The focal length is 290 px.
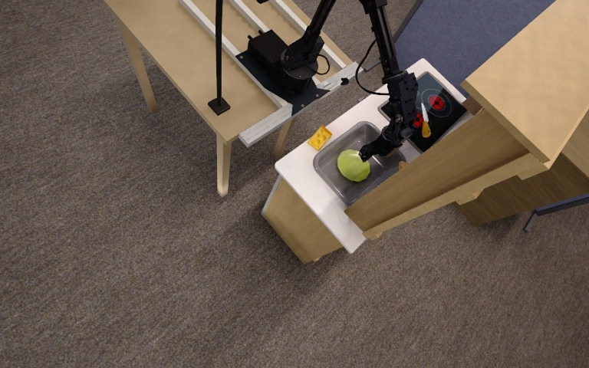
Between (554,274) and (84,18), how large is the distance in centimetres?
264.8

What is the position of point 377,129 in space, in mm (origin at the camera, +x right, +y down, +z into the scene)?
(235, -153, 820)

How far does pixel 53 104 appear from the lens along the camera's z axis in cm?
120.1

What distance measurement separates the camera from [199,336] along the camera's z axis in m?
1.021

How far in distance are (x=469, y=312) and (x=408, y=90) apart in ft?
3.958

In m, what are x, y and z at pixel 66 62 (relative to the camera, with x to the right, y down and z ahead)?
(-1.009, -0.537, 1.283)

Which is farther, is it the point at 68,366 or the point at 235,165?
the point at 235,165

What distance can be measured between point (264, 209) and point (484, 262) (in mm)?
1108

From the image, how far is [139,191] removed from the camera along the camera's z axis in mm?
1155

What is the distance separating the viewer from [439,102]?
0.924 m

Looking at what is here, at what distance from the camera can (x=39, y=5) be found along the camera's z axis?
4.445 feet

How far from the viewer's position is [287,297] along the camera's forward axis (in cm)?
113.8

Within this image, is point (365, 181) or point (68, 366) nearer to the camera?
point (365, 181)

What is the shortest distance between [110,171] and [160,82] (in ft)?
1.578

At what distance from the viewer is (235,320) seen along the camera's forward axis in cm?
106.6

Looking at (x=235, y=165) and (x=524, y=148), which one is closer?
(x=524, y=148)

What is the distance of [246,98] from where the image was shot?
809mm
